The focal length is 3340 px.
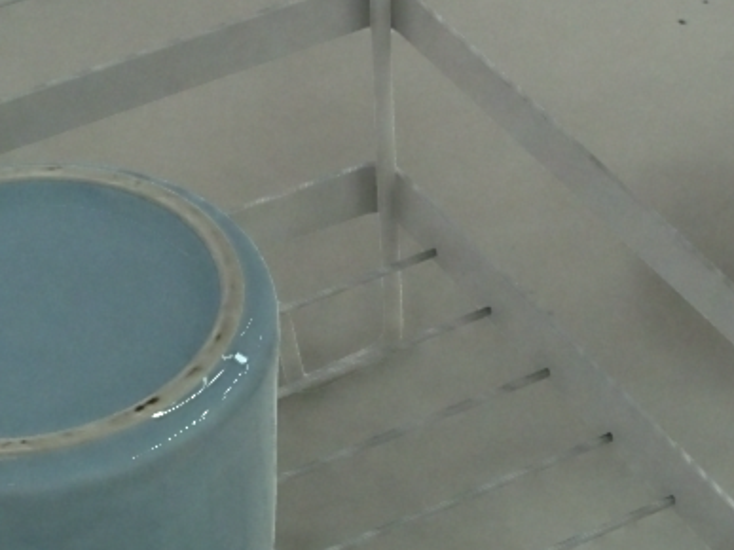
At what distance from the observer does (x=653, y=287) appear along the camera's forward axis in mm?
883

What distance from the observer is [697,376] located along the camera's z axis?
2.805 ft

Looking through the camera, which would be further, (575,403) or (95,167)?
(575,403)

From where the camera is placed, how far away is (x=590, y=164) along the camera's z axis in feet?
2.429

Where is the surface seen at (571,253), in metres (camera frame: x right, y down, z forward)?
(0.055, -0.006, 0.896)

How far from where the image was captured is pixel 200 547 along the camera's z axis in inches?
26.25

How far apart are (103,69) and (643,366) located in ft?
0.565

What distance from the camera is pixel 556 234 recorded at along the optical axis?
0.902 metres

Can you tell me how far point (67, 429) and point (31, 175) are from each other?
81 mm

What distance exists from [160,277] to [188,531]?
55 millimetres

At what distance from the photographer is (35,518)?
2.096 ft

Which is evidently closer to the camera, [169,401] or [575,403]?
[169,401]

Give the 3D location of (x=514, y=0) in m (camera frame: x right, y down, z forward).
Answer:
(0.044, -0.081, 0.990)

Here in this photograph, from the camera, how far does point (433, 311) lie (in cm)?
87.9

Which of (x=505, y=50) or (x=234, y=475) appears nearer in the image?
(x=234, y=475)

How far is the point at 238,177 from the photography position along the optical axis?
92.7 cm
